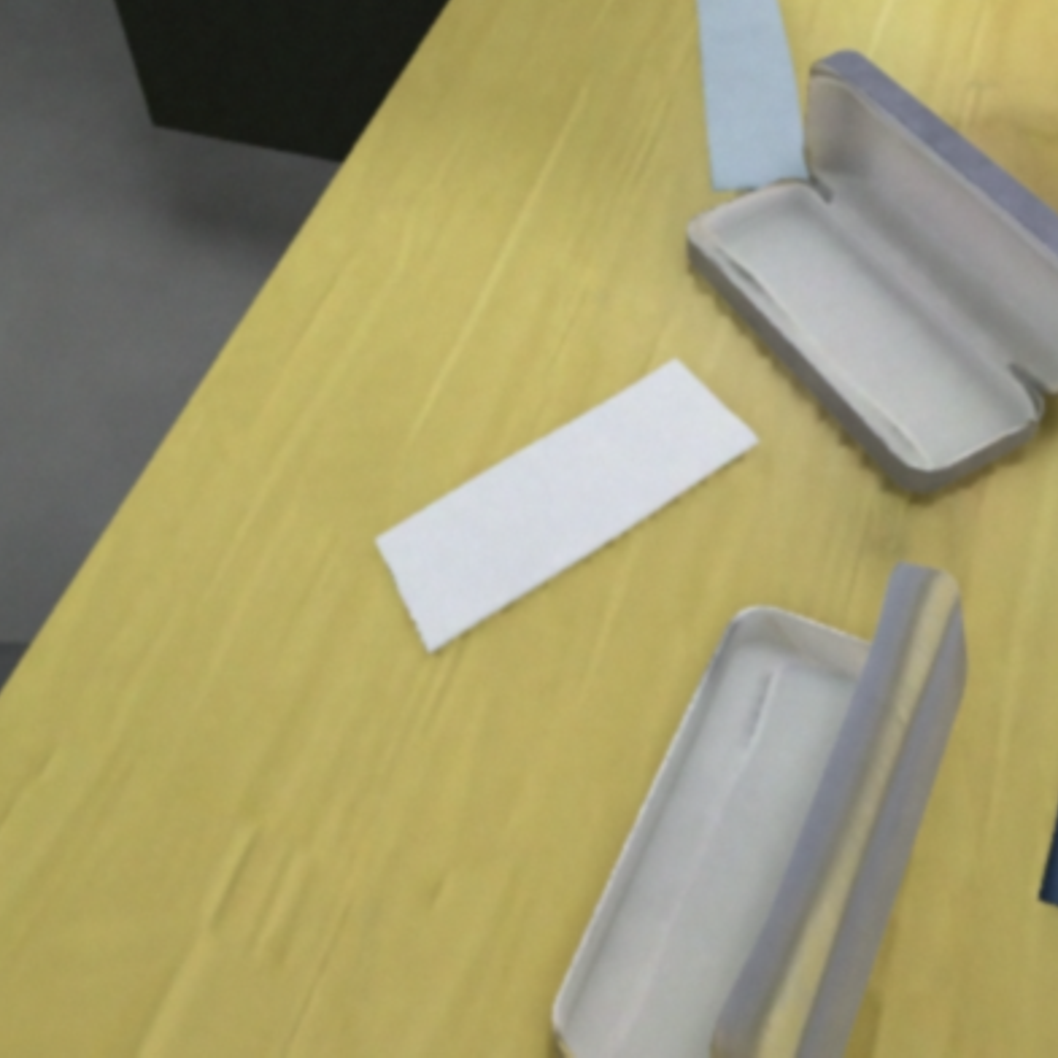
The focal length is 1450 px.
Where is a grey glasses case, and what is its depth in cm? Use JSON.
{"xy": [862, 298], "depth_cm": 59.2}
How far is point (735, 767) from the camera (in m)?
0.467
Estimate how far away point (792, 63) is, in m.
0.690
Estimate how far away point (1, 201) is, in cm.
180.8
